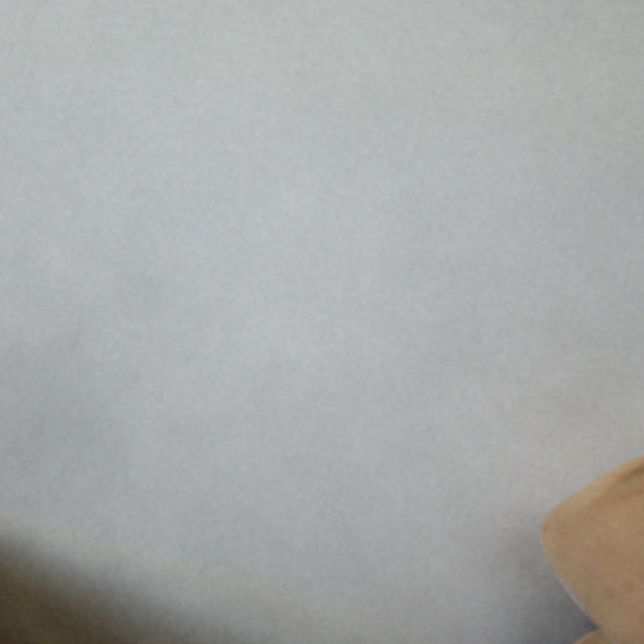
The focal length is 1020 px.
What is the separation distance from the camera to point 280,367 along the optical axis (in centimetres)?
72.1

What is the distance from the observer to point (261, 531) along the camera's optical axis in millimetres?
735

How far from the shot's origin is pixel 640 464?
2.432 ft

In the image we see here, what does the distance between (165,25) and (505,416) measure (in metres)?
0.373

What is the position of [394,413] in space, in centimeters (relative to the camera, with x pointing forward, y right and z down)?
(75.6, 5.2, 6.9)

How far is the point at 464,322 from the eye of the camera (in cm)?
76.3

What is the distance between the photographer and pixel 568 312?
791mm

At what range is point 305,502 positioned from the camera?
74.3 cm

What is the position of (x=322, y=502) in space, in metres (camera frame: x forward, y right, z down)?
(0.747, 0.000, 0.134)

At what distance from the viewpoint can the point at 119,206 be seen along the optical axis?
667 millimetres

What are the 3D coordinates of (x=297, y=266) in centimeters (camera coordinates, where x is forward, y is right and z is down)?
(71.4, -1.8, -3.7)

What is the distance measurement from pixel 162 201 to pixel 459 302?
0.230 m

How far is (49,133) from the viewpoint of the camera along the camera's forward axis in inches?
25.42

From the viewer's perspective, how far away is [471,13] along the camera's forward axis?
28.68 inches
